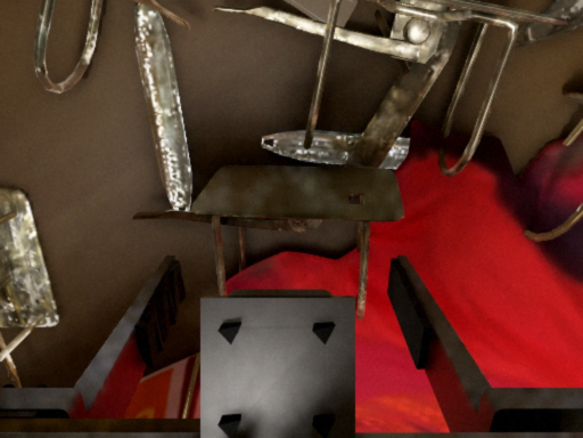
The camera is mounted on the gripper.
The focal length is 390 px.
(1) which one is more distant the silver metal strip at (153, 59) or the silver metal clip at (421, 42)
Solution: silver metal strip
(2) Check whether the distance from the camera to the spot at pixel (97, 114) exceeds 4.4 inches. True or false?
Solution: true
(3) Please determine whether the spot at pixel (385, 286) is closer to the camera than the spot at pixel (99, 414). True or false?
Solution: false
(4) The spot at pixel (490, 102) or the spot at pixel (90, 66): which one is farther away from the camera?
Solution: spot at pixel (90, 66)
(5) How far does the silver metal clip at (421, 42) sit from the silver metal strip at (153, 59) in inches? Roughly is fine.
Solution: 5
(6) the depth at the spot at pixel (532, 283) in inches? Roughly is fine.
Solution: 8
